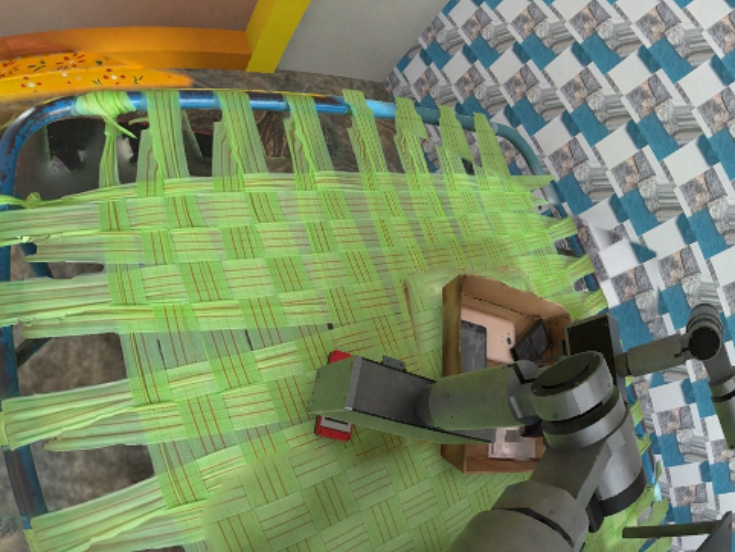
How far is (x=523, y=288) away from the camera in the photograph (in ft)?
2.575

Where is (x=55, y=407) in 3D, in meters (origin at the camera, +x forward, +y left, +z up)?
(0.303, 0.307, -0.130)

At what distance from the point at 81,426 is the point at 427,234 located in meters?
0.587

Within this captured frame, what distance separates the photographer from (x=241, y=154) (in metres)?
0.546

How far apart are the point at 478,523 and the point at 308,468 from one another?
33.9 cm

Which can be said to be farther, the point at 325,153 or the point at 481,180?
the point at 481,180

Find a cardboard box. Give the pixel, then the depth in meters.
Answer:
[485, 288], 0.669 meters

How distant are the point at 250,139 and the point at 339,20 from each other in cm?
85.3

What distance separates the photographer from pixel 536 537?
0.129 meters

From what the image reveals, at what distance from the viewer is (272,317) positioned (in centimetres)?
49.4

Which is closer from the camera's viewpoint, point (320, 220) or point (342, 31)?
point (320, 220)

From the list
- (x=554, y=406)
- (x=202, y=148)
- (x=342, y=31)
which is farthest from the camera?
(x=342, y=31)

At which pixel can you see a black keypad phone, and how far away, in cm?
(540, 336), 72.8 cm

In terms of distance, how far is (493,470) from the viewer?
506 mm

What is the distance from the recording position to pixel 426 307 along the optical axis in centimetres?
63.0

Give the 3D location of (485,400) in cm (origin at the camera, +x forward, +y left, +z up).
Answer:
(24.9, -7.7, -8.0)

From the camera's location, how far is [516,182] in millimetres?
902

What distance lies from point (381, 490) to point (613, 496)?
13.72 inches

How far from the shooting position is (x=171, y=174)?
19.12 inches
